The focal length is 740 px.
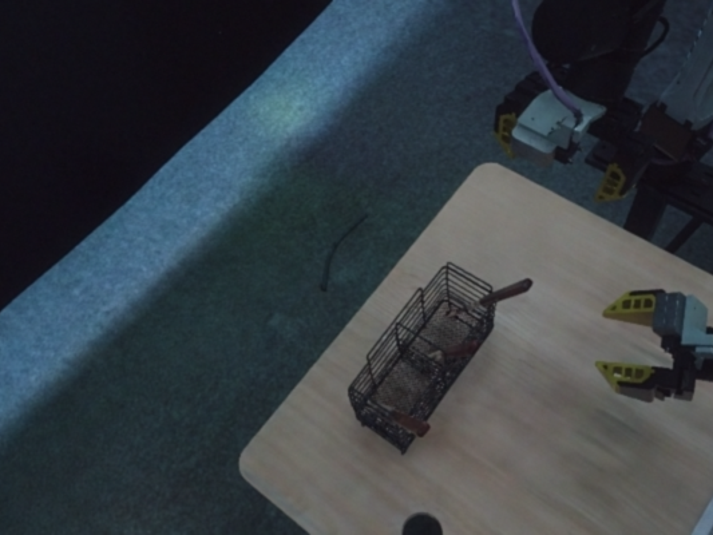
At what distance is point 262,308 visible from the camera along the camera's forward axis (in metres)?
1.758

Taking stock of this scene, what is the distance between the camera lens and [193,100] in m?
1.751

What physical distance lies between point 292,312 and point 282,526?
18.94 inches

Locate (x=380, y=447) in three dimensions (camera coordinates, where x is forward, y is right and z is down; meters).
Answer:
(0.965, 0.031, 0.233)

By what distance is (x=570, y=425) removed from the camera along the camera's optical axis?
0.951 m

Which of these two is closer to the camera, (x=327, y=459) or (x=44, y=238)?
(x=327, y=459)

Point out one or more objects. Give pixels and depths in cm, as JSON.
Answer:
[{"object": "knife", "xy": [494, 297], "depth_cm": 87.3}, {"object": "black wire utensil holder", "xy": [393, 440], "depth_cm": 91.5}]

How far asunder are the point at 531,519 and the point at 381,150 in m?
1.211

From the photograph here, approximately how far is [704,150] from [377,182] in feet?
3.275

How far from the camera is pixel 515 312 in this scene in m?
1.033

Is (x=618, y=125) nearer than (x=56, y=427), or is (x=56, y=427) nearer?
(x=618, y=125)

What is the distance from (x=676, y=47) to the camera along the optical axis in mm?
1989

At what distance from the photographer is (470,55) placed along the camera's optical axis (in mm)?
2059

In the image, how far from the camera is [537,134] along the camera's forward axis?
2.197ft

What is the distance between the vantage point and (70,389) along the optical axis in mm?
1714

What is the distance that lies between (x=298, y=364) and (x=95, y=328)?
51.6 cm

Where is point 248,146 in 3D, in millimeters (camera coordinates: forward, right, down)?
(1997, -292, -326)

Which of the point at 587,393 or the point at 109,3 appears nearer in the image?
the point at 587,393
